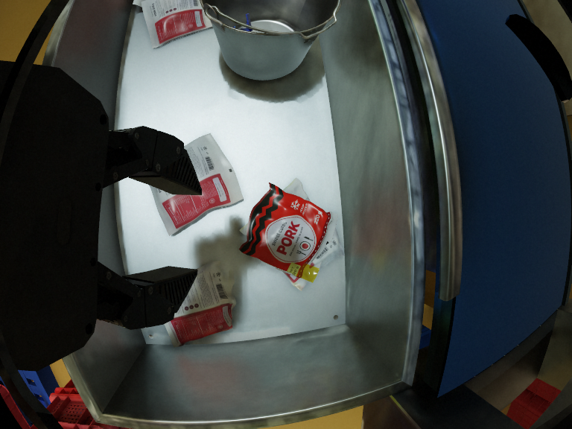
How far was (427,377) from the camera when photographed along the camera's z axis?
0.303m

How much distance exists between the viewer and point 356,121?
0.398 m

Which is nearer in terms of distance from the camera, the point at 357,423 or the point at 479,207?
the point at 479,207

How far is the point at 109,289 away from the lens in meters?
0.100

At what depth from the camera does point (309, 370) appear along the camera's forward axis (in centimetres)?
36.9

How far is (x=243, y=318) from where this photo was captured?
49.1cm

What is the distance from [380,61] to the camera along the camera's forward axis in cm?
29.0

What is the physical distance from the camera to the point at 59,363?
33.19 inches

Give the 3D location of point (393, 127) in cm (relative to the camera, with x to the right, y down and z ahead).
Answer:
(13.8, -11.1, 29.7)

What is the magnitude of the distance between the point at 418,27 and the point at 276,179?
1.191ft

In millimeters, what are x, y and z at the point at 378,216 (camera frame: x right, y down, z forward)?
(139, 3, 369)

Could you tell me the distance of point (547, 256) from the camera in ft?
1.005

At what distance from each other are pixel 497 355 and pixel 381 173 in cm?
38.5

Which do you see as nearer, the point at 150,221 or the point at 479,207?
the point at 479,207

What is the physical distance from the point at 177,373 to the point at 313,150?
1.634 feet

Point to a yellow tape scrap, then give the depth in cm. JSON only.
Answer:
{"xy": [305, 272], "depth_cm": 47.0}

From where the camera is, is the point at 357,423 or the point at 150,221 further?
the point at 357,423

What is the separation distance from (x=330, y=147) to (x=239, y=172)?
19.0cm

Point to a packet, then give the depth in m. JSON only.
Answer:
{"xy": [336, 247], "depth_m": 0.492}
